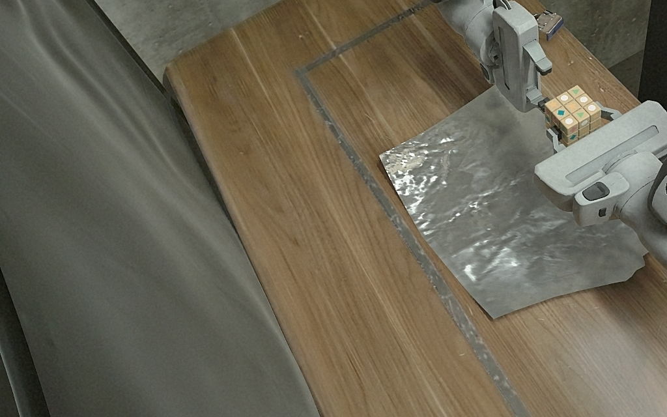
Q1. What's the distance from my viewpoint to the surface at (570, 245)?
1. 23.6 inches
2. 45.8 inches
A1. 2

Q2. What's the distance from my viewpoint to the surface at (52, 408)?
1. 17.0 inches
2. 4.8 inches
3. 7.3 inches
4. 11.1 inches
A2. 4

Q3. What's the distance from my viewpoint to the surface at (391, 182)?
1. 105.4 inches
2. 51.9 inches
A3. 2

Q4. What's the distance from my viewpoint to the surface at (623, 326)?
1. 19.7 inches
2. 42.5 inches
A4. 2

